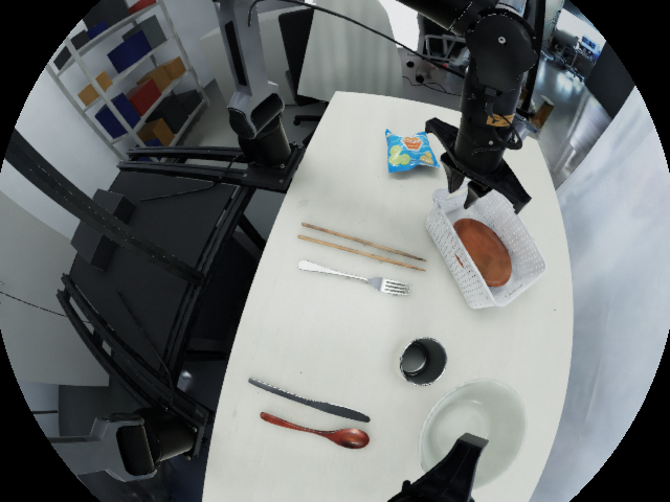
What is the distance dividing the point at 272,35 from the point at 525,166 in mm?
1728

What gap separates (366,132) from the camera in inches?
21.47

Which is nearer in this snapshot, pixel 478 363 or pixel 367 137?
pixel 478 363

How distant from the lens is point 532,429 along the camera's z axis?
0.251 meters

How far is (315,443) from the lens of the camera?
0.981ft

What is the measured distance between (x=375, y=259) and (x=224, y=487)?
1.809 feet

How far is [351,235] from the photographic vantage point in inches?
17.20

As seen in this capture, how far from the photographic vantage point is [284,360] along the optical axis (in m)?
0.359

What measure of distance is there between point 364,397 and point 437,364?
127 mm

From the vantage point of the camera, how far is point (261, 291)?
40.8 centimetres

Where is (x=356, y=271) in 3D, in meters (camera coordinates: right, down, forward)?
(0.037, 0.036, 0.410)

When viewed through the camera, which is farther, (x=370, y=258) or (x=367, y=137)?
(x=367, y=137)

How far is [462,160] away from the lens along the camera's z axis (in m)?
0.225

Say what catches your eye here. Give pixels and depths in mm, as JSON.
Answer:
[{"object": "white basket", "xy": [472, 288], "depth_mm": 334}, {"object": "metal fork", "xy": [377, 281], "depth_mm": 394}, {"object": "metal table knife", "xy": [332, 407], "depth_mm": 322}, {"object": "reddish brown wooden spoon", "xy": [359, 440], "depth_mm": 293}]

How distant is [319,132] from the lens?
1.828 ft

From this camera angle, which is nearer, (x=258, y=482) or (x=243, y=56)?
(x=243, y=56)

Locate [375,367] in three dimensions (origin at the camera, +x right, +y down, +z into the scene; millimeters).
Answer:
(65, 187, 345)

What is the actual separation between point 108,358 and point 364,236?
2.386ft
